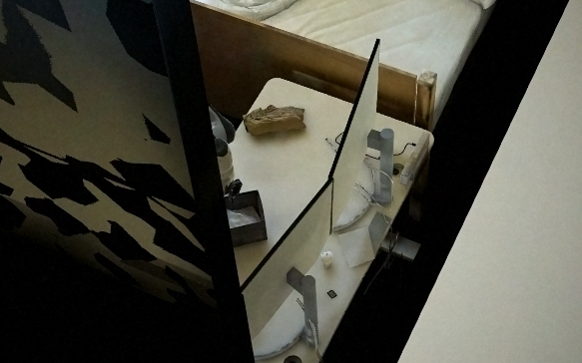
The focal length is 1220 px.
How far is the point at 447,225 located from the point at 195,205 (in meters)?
3.106

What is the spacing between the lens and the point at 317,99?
16.061 ft

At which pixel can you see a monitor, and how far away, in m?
(279, 282), 3.967 m

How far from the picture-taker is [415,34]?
17.233ft

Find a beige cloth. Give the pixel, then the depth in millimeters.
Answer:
[291, 115], 4747 millimeters

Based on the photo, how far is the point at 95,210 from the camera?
9.830 ft

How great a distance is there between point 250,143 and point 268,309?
0.970 meters

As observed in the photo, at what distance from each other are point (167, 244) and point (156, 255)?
343mm

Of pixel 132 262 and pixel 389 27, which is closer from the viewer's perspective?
pixel 132 262

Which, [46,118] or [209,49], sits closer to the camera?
[46,118]

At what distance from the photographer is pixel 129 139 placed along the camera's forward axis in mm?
2615

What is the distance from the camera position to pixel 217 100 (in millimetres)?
5482

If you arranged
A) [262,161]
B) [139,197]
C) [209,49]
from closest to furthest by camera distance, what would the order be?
[139,197] → [262,161] → [209,49]

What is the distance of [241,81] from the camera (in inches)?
207.41

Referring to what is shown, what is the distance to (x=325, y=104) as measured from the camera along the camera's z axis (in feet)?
16.008

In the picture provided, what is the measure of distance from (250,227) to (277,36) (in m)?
0.879

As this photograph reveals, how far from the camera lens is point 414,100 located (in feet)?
15.802

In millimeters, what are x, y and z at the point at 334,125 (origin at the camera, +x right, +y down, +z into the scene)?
(174, -223, 4819)

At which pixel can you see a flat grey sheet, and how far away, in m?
(373,229), 4.537 m

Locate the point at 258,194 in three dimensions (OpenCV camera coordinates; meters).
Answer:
(-0.122, 0.050, 4.501)
